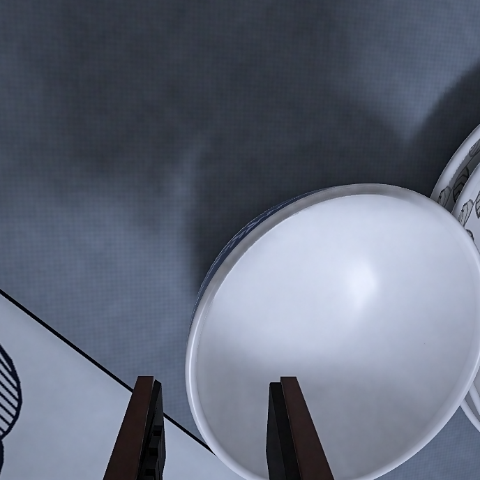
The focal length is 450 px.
Getting the TCP in line with pixel (471, 289) takes 99 millimeters to the right and 8 millimeters up.
For the fingers to line up with pixel (189, 264), the hand should shift 11 millimeters to the left.
Looking down the gripper's axis, the fingertips are behind pixel (189, 264) by 81 millimeters.
The side of the gripper that pixel (169, 281) is on is the left.
